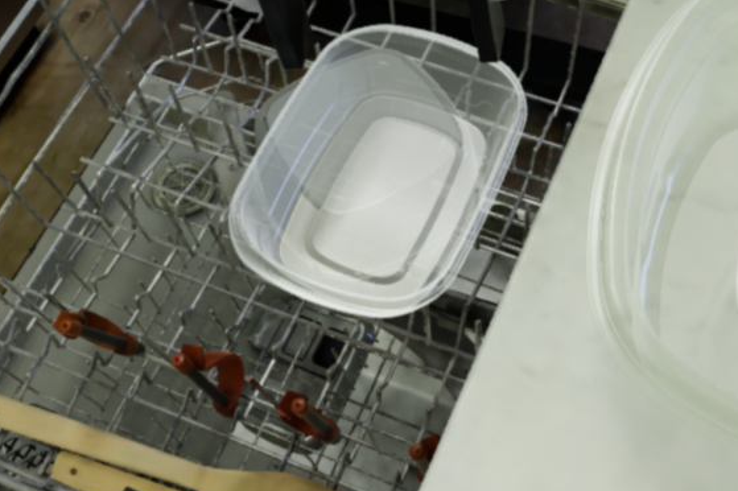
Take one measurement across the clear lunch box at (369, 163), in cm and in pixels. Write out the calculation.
Real size ~ 15.9 cm
Edges: (277, 117), (484, 221)
Apparent size = sqrt((484 - 277)**2 + (221 - 117)**2) = 232 px
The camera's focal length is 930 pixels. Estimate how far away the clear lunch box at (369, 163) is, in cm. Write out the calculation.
Depth = focal length * real size / apparent size = 930 * 15.9 / 232 = 63.7 cm
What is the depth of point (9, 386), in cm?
110.0
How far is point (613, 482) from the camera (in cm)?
29.6
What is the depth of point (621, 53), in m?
0.367
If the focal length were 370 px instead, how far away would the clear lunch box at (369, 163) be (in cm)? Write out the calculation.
Depth = focal length * real size / apparent size = 370 * 15.9 / 232 = 25.4 cm
